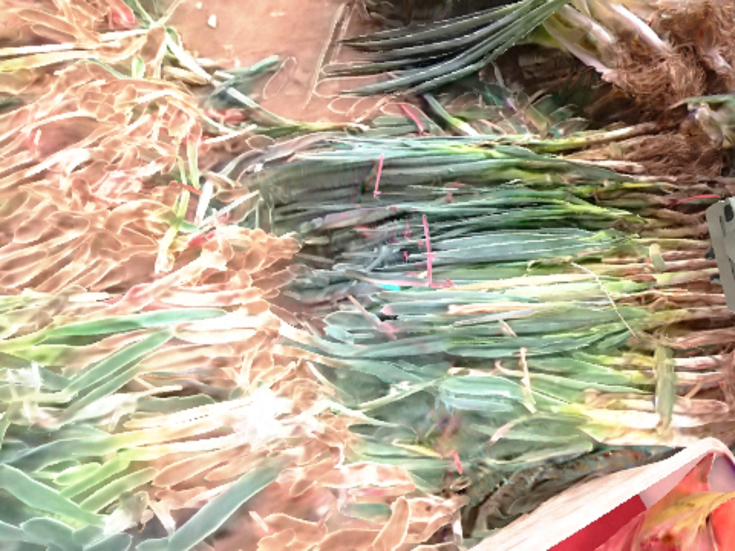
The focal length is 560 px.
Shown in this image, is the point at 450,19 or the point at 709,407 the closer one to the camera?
the point at 709,407

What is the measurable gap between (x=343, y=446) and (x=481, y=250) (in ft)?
1.688

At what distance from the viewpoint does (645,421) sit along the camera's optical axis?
1035mm

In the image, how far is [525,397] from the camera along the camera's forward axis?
41.89 inches

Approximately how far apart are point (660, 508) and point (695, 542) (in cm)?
8.8

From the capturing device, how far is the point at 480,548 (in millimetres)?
903

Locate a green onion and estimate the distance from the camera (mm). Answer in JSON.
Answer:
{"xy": [587, 288], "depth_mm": 1138}

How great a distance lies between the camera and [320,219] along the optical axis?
4.803 ft

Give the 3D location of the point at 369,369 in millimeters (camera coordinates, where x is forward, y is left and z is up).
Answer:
(1123, -5, -188)

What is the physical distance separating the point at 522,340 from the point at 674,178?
18.95 inches

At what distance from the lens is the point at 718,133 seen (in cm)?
115.4

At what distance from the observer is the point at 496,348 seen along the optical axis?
1.111 metres

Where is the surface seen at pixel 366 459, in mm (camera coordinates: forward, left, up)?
(1054, 1, -347)

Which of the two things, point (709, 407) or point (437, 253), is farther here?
point (437, 253)

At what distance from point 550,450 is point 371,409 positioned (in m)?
0.351

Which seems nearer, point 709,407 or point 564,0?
point 709,407

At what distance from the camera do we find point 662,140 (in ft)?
3.977

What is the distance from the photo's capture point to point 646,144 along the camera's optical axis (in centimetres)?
122.5
